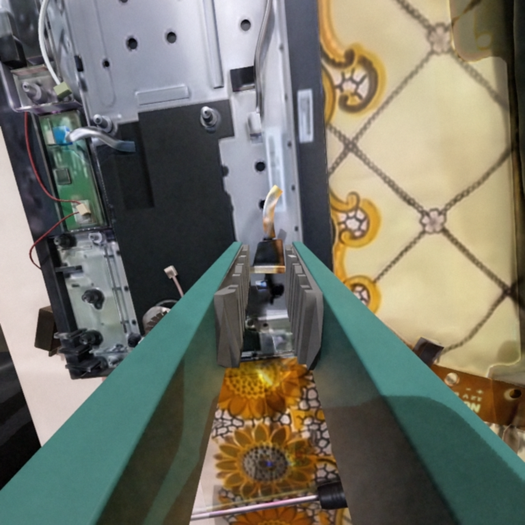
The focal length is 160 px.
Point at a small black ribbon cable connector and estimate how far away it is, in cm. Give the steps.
Position in the image: (268, 256)
Opposite edges: (267, 240), (267, 273)
Apparent size = 273 - 240 = 33 px
Actual size ≈ 1.5 cm
Depth = focal length · actual size / apparent size = 160 · 1.5 / 33 = 7.3 cm
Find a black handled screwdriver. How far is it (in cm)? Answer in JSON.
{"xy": [333, 500], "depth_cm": 11.9}
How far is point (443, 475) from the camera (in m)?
0.012
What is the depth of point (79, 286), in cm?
10.2
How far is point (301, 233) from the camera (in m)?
0.093
